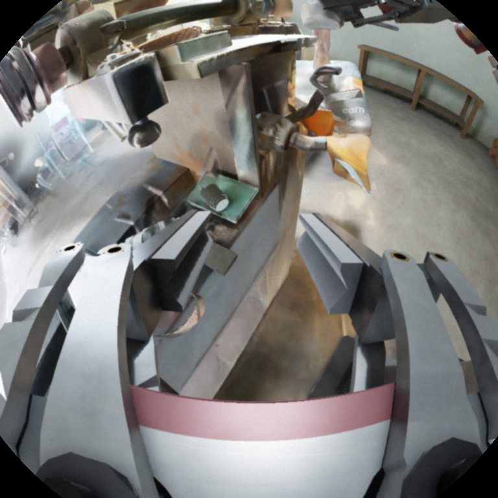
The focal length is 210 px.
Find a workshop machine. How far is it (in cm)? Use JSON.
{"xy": [189, 89], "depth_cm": 26.7}
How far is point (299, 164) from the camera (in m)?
0.499
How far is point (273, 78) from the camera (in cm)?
30.5
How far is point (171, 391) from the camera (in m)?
0.238
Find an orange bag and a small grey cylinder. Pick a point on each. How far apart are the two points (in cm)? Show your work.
Orange bag: pixel (347, 152), depth: about 43.7 cm
Small grey cylinder: pixel (218, 197), depth: about 34.1 cm
Offset in the image plane: about 31.8 cm
Depth offset = 43.7 - 34.1 = 9.6 cm
Distance = sqrt(offset in the image plane^2 + depth offset^2) = sqrt(31.8^2 + 9.6^2) = 33.2 cm
